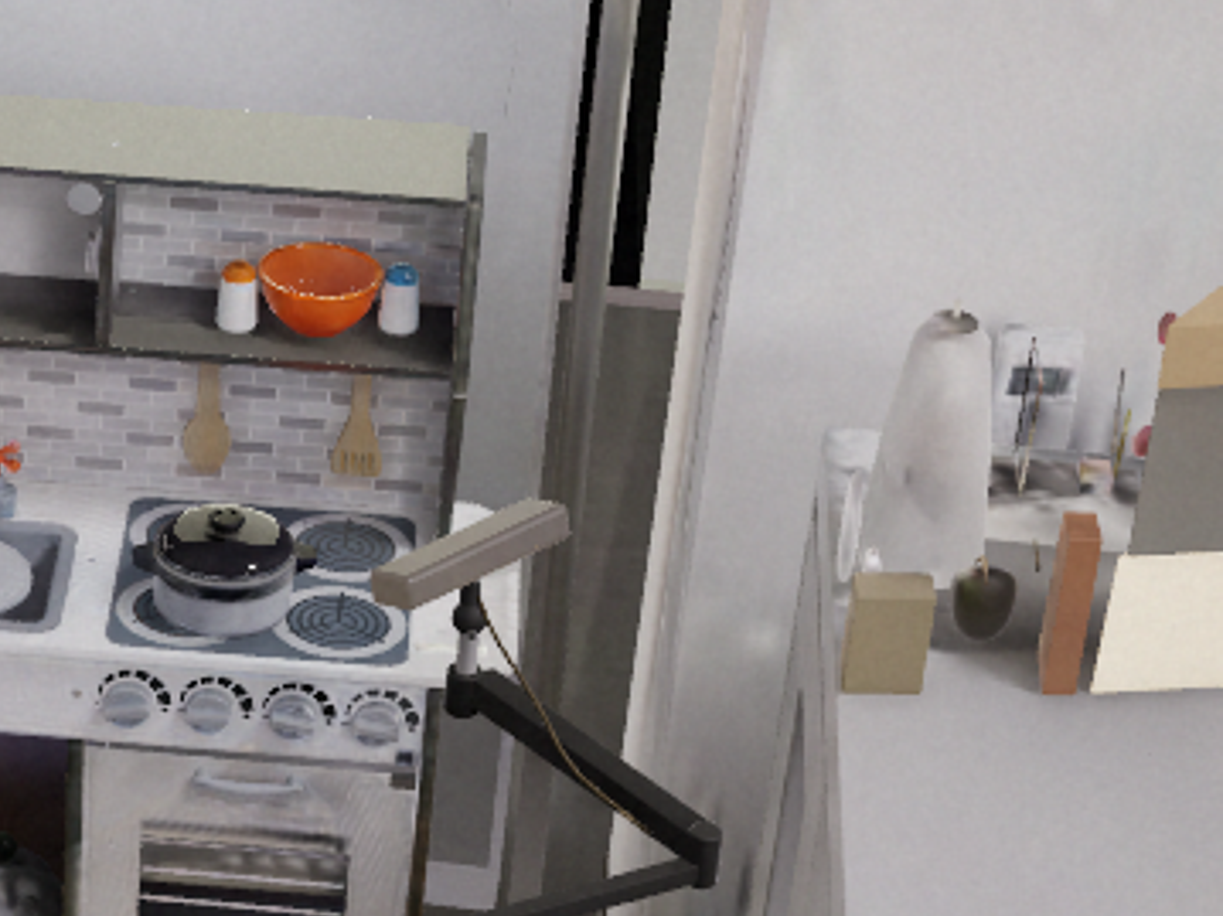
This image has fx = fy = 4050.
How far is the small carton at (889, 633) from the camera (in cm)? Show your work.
Physical size ≈ 9.1 cm
Endpoints: (889, 572), (889, 694)
Apparent size = 694 - 572 = 122 px
Distance from the camera = focal length · physical size / apparent size = 4050 · 9.1 / 122 = 302.1 cm
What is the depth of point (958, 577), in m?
3.08
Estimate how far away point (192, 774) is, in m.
3.51
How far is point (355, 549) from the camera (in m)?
3.59
